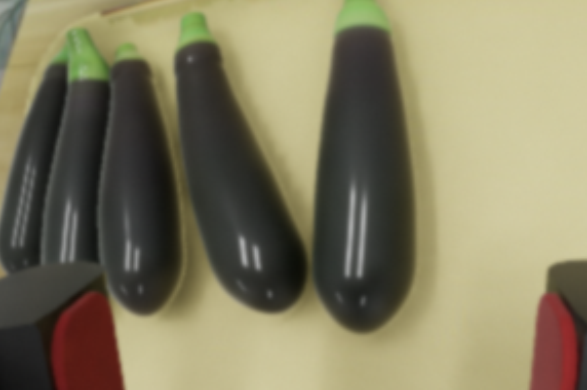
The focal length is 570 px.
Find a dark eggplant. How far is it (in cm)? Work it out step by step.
Position in the image: (368, 189)
Opposite edges: (318, 158), (414, 158)
Apparent span = 414 - 318 = 96 px
Actual span ≈ 3.9 cm
Distance = focal length × actual span / apparent span = 570 × 3.9 / 96 = 23.2 cm
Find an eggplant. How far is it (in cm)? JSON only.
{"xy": [132, 157], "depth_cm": 26.1}
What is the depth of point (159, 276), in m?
0.253
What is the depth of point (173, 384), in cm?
28.3
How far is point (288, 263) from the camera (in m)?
0.232
